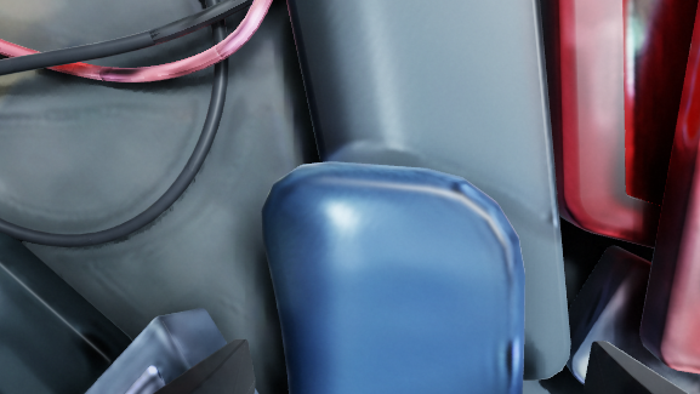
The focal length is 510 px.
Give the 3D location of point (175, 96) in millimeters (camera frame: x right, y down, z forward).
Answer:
(-48, -28, 146)

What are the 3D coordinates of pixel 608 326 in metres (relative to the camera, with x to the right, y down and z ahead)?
(0.065, 0.033, 0.123)

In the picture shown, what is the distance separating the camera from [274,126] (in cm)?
14.5

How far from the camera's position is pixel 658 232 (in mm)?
113

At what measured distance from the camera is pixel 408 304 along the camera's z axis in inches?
4.38

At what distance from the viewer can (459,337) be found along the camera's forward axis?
111 mm

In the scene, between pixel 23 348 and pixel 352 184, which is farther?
pixel 23 348

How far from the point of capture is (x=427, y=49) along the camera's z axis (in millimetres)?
119

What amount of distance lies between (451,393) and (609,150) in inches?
2.63

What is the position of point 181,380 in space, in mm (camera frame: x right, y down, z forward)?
(-29, 32, 91)

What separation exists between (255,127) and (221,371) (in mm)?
71

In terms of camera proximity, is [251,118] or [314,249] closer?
[314,249]

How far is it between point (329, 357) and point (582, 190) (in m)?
0.070

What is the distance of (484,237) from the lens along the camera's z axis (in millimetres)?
107

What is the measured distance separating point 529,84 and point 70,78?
0.123 meters

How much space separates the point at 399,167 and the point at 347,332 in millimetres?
39

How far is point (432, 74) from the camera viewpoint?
12.0cm

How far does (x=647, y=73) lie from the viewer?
0.373ft

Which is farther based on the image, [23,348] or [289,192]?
[23,348]

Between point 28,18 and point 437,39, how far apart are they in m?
0.112

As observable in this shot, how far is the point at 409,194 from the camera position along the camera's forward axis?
0.107 meters
